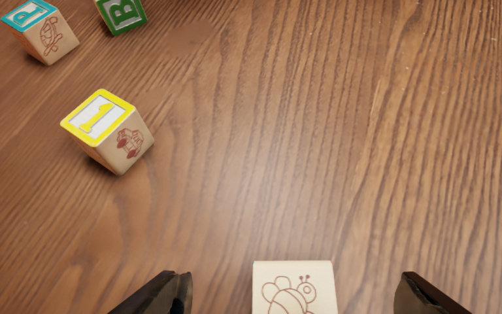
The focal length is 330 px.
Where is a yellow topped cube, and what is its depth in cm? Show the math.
Location: (99, 129)
Endpoints: (83, 102), (139, 158)
Size in the image = √((139 − 83)² + (158 − 102)²) = 79 px
Actual size ≈ 4.2 cm
Depth = focal length × actual size ÷ size in the image = 330 × 4.2 ÷ 79 = 17.5 cm
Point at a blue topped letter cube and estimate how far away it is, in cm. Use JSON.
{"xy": [48, 33], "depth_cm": 22.9}
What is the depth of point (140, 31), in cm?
25.5
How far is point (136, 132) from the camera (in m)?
0.179
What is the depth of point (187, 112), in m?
0.207
